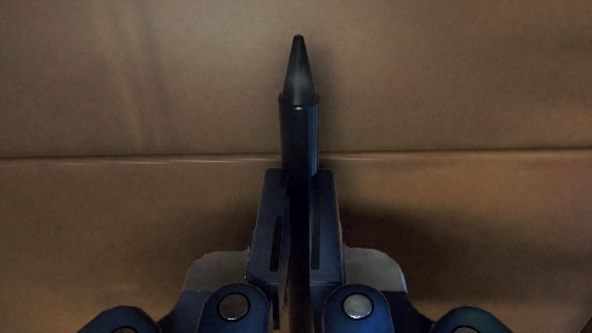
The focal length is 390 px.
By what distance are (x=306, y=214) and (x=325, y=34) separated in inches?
1.89

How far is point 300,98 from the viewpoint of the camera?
0.283 ft

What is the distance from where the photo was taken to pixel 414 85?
0.353 feet

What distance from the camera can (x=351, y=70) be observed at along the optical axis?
10.5cm

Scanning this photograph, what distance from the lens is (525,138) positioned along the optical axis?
4.64 inches

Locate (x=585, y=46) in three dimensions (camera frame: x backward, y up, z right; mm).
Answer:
(-100, 32, 77)

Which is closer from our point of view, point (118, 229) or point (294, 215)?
point (294, 215)

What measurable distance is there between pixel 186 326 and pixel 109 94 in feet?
0.230

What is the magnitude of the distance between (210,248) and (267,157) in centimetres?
4.5

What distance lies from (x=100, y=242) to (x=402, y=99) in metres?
0.113

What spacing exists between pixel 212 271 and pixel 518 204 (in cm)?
10.3

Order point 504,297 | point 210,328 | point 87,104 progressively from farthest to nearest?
point 504,297, point 87,104, point 210,328

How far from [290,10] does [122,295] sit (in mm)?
129

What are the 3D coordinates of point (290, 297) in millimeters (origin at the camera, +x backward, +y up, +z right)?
(-135, -45, -2)

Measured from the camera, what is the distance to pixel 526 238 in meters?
0.138

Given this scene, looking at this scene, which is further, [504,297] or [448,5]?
[504,297]

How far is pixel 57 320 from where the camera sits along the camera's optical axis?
0.169 meters

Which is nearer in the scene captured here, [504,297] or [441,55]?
[441,55]

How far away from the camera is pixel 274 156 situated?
0.118m

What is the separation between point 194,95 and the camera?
110 mm

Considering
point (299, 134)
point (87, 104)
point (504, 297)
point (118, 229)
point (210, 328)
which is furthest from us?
point (504, 297)

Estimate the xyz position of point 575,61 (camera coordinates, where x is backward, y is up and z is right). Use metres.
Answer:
(-0.103, 0.028, 0.076)

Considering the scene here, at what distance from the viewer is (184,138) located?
119 mm
